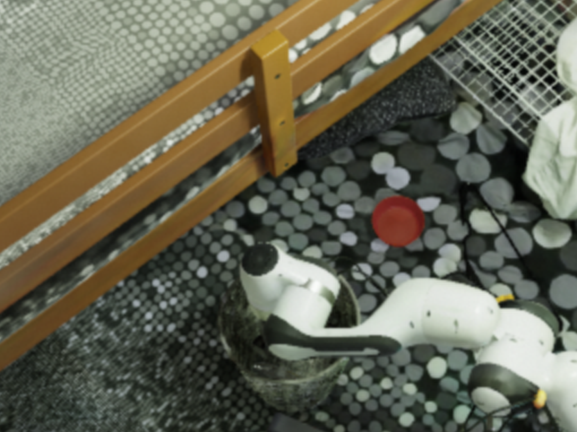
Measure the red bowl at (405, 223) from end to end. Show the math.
True span ≈ 12.0 cm
Edges: (398, 195), (398, 247)
Apparent span = 247 - 195 = 52 px
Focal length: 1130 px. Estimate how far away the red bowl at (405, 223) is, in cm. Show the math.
Depth = focal length * true span / apparent span = 1130 * 12.0 / 52 = 260.8 cm
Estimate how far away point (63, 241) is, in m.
1.620
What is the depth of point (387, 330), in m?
1.891
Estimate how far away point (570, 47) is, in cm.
234.0
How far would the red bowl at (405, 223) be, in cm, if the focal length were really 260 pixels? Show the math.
Depth = focal length * true span / apparent span = 260 * 12.0 / 52 = 60.0 cm
